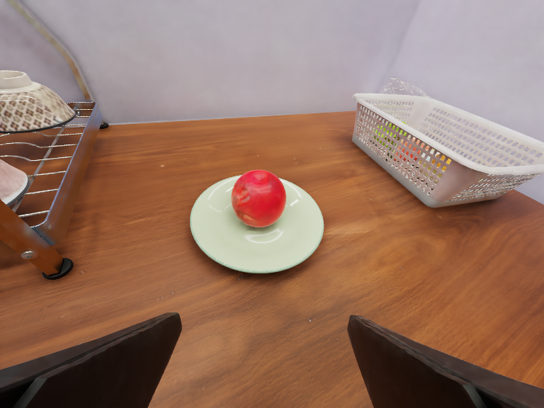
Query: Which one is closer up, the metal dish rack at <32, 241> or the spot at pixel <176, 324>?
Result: spot at pixel <176, 324>
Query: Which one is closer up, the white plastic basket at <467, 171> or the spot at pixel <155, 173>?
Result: white plastic basket at <467, 171>
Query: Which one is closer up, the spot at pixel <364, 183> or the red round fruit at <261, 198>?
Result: red round fruit at <261, 198>
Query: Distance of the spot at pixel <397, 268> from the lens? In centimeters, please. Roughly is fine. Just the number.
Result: 27
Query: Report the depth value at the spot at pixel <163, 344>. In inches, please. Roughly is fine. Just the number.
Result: 4
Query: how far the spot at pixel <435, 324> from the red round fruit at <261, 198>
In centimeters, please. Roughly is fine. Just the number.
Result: 24
